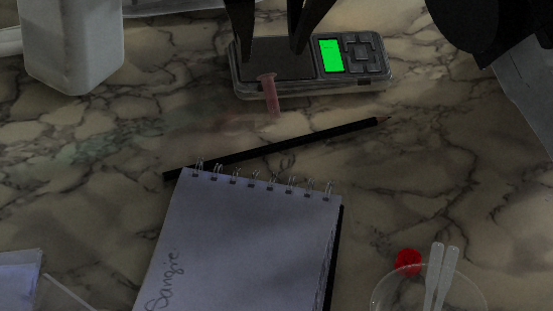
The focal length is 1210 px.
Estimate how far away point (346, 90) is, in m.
0.92
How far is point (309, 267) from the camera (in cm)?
76.4
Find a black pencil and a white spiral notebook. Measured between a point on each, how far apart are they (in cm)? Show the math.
Black pencil: pixel (253, 154), depth ≈ 85.2 cm
White spiral notebook: pixel (247, 271), depth ≈ 75.6 cm
Difference across the image ≈ 6.4 cm
Depth difference = 85.2 − 75.6 = 9.6 cm
Straight-line distance = √(difference across the image² + depth difference²) = √(6.4² + 9.6²) = 11.5 cm
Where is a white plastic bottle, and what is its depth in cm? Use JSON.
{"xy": [83, 43], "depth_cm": 85.3}
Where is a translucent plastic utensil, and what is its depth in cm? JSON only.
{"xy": [452, 254], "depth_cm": 72.3}
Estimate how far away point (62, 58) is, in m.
0.86
